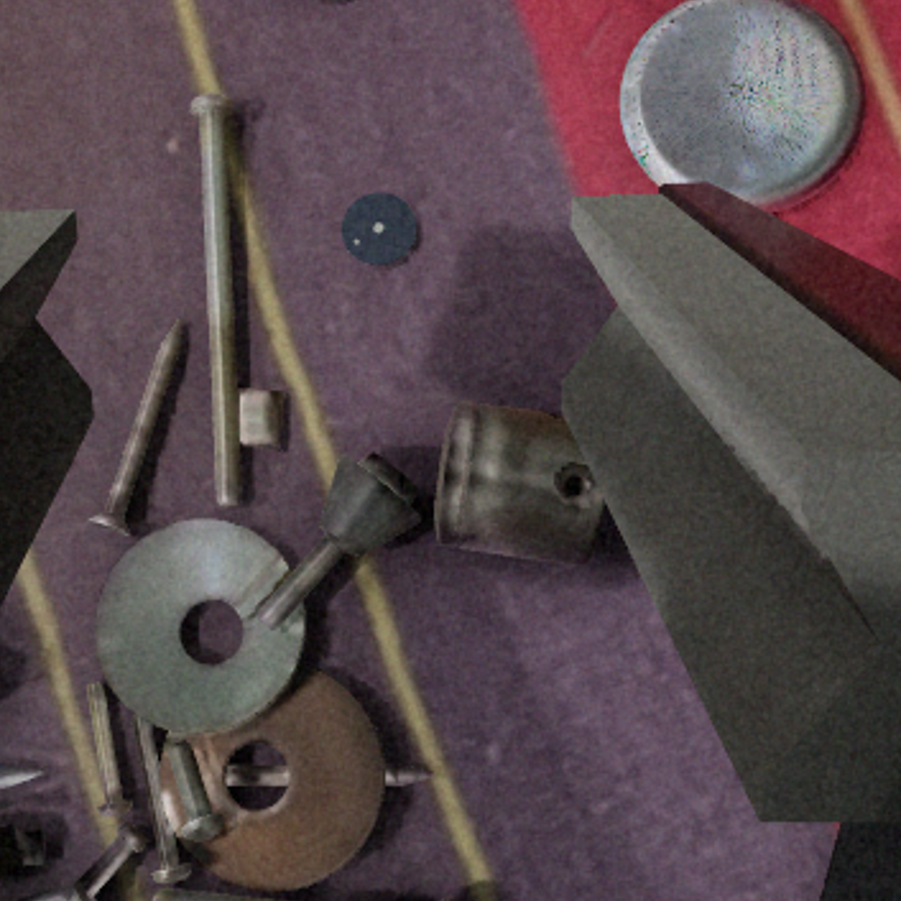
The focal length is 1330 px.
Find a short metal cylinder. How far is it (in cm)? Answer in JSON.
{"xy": [521, 453], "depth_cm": 16.2}
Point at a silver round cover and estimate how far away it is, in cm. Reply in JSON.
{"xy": [756, 134], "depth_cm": 17.9}
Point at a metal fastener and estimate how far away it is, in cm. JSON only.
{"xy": [123, 486], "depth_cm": 18.0}
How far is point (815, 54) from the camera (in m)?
0.18
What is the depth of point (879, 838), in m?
0.17
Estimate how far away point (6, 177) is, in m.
0.19
